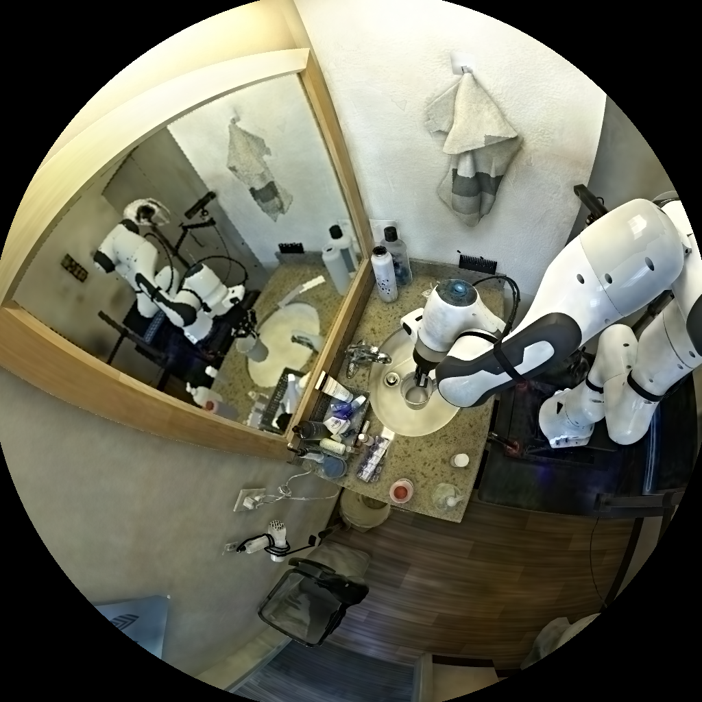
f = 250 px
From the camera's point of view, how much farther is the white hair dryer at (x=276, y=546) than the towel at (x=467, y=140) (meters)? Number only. 0.226
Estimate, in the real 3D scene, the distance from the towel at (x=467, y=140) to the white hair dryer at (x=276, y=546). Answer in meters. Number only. 1.289
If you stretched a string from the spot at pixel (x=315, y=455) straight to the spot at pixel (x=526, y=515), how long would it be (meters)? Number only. 1.473
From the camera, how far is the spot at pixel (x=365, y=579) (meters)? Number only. 1.129
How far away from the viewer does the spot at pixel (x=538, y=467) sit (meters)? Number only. 0.572
